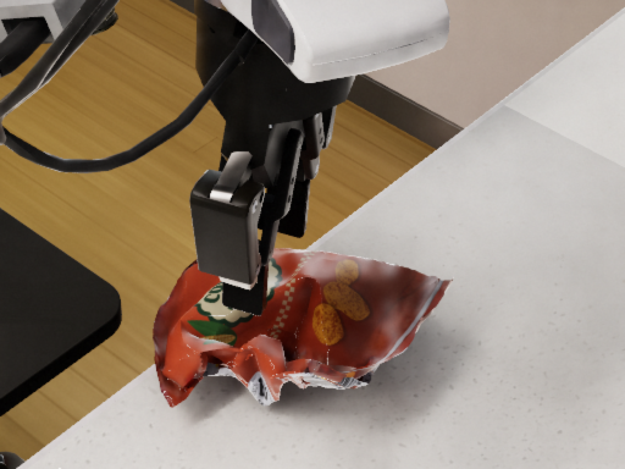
Work out how far pixel (476,39) is from the camera's viewpoint.
Answer: 206.3 cm
From this vantage point, how far off is pixel (188,128)?
Answer: 224.0 cm
Say the depth of pixel (382,231).
Answer: 79.7 cm
Find out if the red chip bag at (366,318) is farther than 110 cm from the camera
Answer: nope
Of pixel (414,282) and pixel (591,116), which sits deeper in the scene?
Answer: pixel (591,116)
